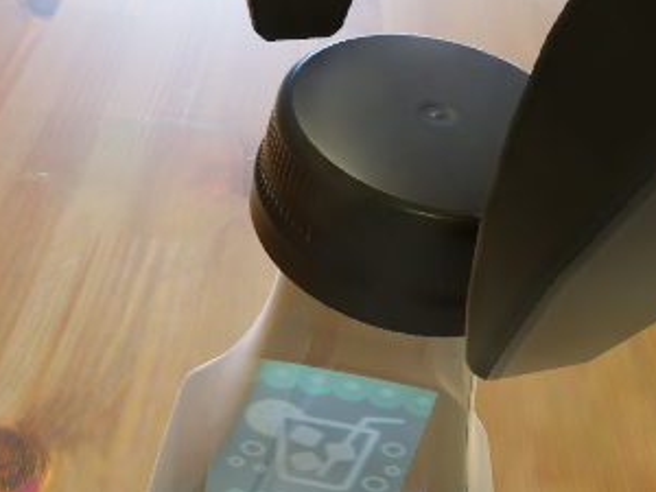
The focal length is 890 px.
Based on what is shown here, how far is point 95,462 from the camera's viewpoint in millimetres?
282

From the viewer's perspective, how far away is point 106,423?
294 mm

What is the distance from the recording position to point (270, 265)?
36.2 centimetres

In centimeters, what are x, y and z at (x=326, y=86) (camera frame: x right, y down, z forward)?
(0.0, -2.0, 10.9)

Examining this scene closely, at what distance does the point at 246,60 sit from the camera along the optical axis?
477mm

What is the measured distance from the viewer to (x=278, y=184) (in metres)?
0.105

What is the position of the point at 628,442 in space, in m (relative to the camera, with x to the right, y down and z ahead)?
(0.105, 0.069, 0.325)

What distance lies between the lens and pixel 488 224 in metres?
0.076

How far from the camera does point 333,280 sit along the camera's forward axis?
10.2cm

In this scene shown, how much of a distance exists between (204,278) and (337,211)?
25.8 cm

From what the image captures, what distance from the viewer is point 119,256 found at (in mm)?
352

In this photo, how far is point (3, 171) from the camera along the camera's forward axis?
37.9 centimetres

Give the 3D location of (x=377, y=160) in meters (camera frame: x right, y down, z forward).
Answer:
(0.005, -0.010, 0.099)

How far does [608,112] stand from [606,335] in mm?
32
